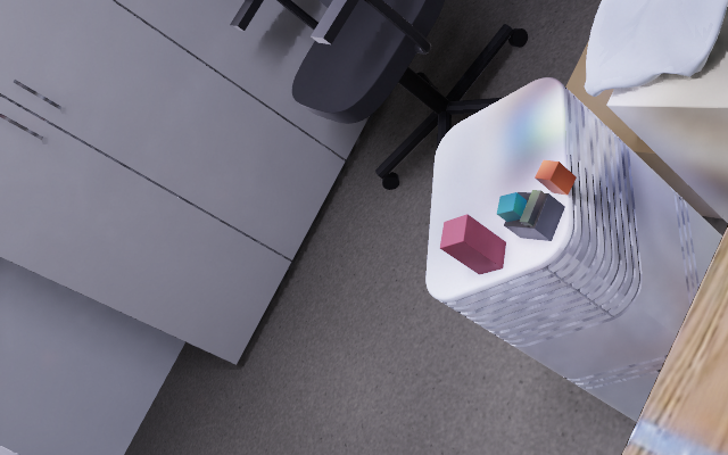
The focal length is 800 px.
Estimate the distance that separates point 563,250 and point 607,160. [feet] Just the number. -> 0.8
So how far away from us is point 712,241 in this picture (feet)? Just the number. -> 4.9
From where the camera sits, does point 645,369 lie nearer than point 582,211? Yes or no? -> No
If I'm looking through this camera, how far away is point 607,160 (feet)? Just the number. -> 4.2
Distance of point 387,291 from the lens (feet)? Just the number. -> 7.7
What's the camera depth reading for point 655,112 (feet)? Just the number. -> 4.1
